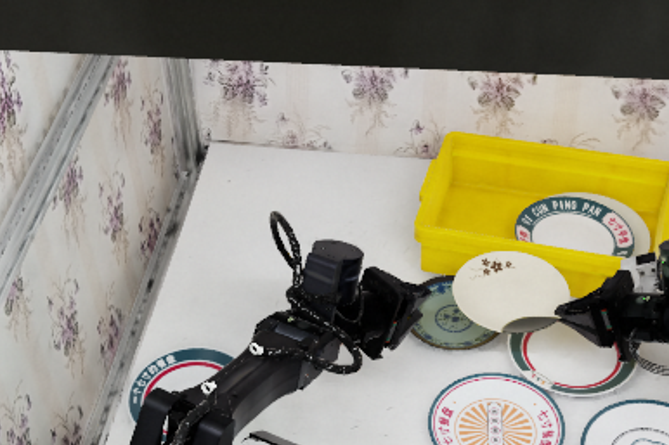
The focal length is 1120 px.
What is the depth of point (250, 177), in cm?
191.5
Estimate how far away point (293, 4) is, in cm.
55.3
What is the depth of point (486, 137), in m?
1.789
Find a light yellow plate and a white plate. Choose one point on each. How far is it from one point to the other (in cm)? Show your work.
Light yellow plate: pixel (498, 300), depth ~ 149.5 cm
White plate: pixel (506, 418), depth ~ 152.7 cm
Offset in the image plane ~ 16.1 cm
Depth offset = 152.7 - 149.5 = 3.2 cm
Straight-line distance = sqrt(offset in the image plane**2 + depth offset**2) = sqrt(16.1**2 + 3.2**2) = 16.4 cm
